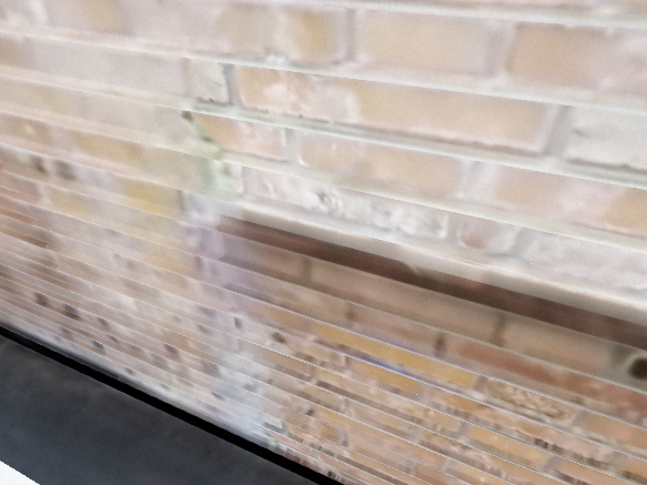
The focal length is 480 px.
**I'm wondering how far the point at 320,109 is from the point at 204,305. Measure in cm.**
44.1

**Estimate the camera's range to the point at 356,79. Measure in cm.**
45.1

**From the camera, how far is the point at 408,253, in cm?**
55.6

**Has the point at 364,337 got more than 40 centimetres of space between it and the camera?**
Yes

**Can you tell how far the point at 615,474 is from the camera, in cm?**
63.1

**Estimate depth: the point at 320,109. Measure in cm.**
48.7

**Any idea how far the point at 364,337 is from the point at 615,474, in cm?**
36.0

